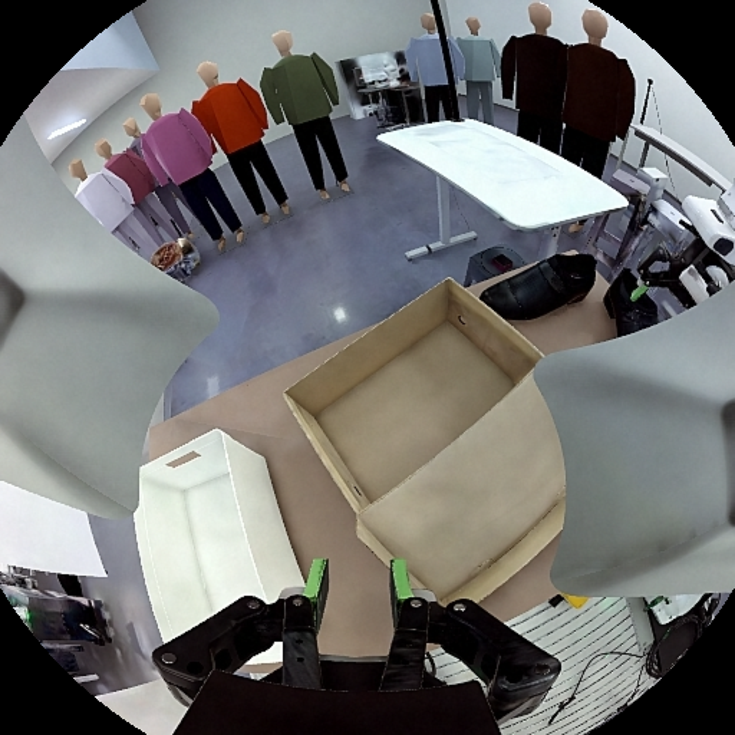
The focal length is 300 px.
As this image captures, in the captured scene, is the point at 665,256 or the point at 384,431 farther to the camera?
the point at 384,431

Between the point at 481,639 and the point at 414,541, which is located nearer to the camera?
the point at 481,639

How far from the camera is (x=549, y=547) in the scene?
33.3 centimetres

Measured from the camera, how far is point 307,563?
399 millimetres

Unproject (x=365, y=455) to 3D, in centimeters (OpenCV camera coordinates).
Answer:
(-0.4, 14.5, 47.0)

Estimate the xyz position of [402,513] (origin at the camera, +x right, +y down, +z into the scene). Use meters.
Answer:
(0.043, 0.177, 0.327)

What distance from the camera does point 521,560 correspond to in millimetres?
312

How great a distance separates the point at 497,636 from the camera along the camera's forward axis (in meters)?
0.07

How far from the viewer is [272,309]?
194.3 cm

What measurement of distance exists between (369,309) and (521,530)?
5.053 ft

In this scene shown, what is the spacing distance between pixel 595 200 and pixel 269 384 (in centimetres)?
110.6

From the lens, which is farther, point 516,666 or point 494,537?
point 494,537

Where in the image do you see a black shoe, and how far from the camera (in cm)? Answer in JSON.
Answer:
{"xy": [547, 277], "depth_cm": 46.8}

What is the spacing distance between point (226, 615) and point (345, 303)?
5.947ft

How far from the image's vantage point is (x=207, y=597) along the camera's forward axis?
0.38 metres

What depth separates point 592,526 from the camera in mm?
12

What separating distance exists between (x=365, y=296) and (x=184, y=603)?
1.74 meters

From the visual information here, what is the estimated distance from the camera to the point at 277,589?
30.1 centimetres
